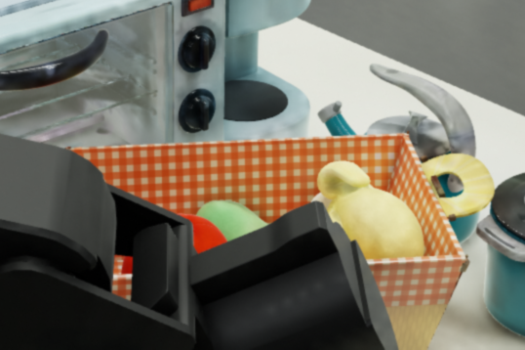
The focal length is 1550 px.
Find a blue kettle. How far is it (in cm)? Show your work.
Pixel: (459, 135)
Endpoints: (400, 71), (476, 153)
Apparent size = sqrt((476 - 400)^2 + (153 - 71)^2) = 112 px
True size ≈ 8.8 cm
Depth = focal length * true size / apparent size = 1550 * 8.8 / 112 = 121.8 cm
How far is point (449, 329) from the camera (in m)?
1.131
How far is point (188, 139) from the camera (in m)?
1.241
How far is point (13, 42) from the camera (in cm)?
108.9
